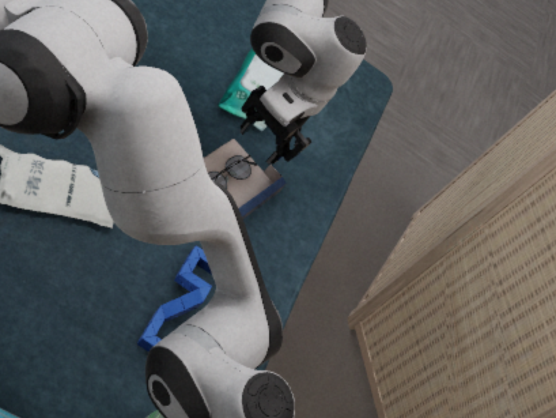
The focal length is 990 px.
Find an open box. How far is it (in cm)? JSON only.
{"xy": [252, 192], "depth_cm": 184.4}
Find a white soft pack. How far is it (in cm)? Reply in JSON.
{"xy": [18, 170], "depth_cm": 158.4}
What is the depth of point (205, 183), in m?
1.05
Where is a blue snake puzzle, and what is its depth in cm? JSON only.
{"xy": [195, 294], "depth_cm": 158.3}
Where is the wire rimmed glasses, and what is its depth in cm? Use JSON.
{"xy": [242, 170], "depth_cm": 185.8}
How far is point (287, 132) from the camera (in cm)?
163.7
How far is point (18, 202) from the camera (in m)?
1.56
